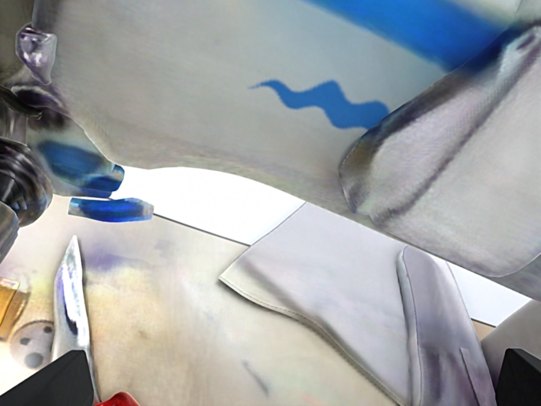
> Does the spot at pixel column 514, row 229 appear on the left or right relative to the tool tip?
right
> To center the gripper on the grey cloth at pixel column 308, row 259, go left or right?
right
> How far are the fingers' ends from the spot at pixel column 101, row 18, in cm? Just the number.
8.5
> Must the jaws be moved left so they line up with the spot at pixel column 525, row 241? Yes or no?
No.
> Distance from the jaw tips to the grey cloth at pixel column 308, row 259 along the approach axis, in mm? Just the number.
204
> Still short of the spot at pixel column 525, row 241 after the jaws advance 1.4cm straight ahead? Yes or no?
Yes.
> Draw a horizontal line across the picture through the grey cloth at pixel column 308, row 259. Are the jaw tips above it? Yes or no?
No.
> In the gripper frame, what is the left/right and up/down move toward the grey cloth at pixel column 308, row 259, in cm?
1.6 to the right, 10.0 down
